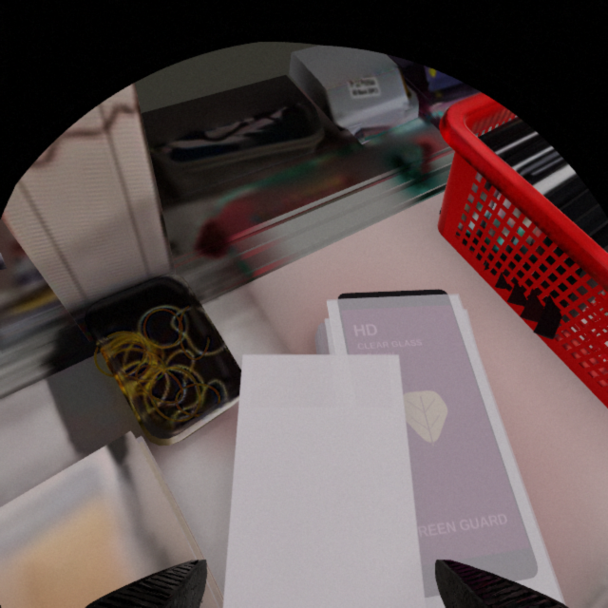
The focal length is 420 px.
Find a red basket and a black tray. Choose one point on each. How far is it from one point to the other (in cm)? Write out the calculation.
Red basket: pixel (470, 159), depth ≈ 27.3 cm
Black tray: pixel (130, 313), depth ≈ 26.7 cm
Difference across the image ≈ 23.8 cm
Depth difference = 27.3 - 26.7 = 0.6 cm
Total distance = √(difference across the image² + depth difference²) = √(23.8² + 0.6²) = 23.8 cm
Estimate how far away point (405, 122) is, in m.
0.442
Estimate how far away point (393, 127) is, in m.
0.435
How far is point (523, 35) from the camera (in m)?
0.014
